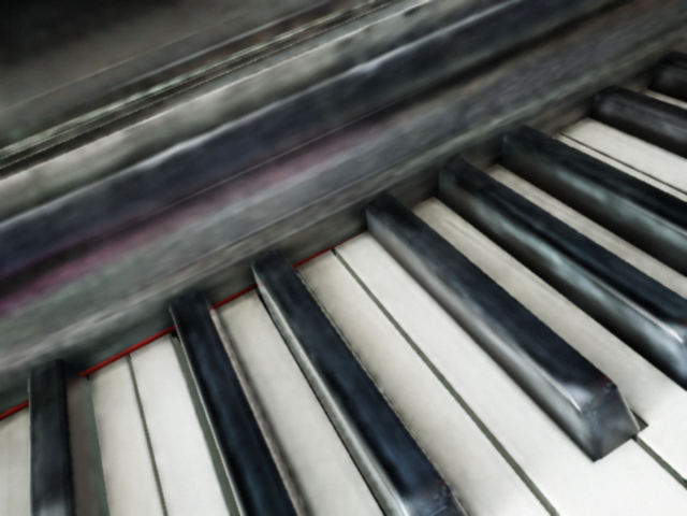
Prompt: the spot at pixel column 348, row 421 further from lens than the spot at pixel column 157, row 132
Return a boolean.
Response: false

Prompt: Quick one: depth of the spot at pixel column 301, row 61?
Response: 150mm

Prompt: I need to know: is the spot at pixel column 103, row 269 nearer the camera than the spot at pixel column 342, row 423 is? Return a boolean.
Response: false

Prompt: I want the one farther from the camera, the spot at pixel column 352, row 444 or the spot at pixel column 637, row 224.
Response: the spot at pixel column 637, row 224

